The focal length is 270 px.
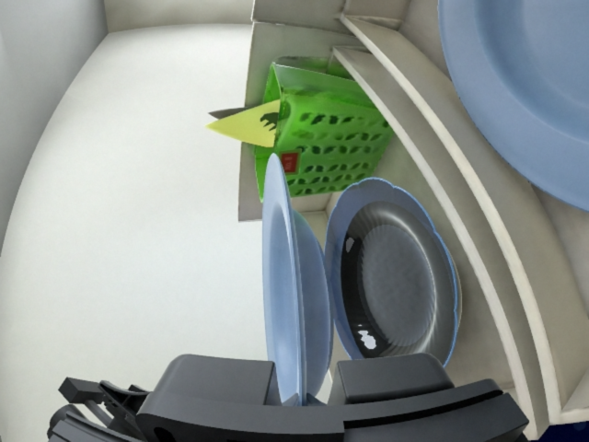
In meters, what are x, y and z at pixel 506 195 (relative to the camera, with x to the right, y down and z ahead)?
(0.128, -0.015, 0.127)

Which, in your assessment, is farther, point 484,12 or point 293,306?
point 293,306

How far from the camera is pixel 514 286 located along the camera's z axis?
12.0 cm

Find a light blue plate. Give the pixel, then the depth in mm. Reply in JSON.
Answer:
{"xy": [311, 343], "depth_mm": 142}

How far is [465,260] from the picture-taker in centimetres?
21.5

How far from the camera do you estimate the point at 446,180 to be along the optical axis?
6.28 inches

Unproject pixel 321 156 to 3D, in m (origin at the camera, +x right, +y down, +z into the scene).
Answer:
(0.031, -0.075, 0.304)

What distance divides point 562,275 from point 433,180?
0.365 ft

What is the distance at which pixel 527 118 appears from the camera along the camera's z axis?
118mm

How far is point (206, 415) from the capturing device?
1.15 inches

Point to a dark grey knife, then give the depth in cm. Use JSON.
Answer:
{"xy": [218, 114], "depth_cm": 32.6}

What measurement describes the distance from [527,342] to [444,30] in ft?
0.77

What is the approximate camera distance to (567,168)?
9.6 centimetres

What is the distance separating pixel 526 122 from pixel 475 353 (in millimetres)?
204

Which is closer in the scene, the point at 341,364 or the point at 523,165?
the point at 341,364

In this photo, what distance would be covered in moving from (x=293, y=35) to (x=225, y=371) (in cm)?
31.9

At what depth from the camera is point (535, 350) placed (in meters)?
0.10

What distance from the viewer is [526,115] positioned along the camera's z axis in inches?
4.66
